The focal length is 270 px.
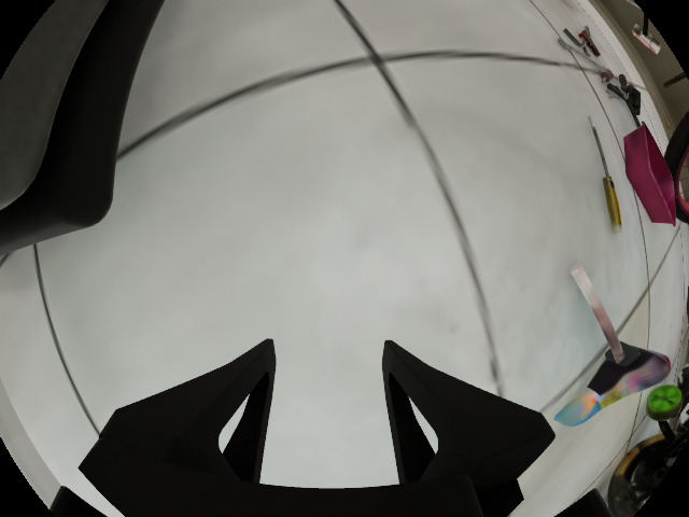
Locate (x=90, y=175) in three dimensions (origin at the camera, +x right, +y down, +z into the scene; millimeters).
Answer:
(-166, -55, 113)

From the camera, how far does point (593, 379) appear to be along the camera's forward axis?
224 millimetres

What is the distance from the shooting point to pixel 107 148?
126 millimetres

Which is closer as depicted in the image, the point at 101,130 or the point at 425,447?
the point at 425,447

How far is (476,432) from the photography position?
0.039 meters

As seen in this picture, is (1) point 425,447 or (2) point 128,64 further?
(2) point 128,64

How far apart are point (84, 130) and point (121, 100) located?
0.169 feet

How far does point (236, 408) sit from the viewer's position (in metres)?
0.061

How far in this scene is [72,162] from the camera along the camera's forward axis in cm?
9.6

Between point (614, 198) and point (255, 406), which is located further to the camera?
point (614, 198)

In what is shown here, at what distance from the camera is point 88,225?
0.129 metres

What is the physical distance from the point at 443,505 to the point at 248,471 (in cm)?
7.3

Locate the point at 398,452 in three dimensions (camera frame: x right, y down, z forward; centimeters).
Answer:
(2.0, 7.0, 7.8)

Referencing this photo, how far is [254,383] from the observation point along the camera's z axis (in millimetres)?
78

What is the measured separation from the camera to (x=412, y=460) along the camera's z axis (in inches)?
2.87

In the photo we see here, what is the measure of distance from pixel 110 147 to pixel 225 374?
0.190 metres

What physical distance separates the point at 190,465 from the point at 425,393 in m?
0.058

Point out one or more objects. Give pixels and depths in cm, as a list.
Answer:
- multicoloured saddle (617, 380): 18.2 cm
- pink plastic tray (631, 166): 25.5 cm
- yellow screwdriver (614, 214): 24.0 cm
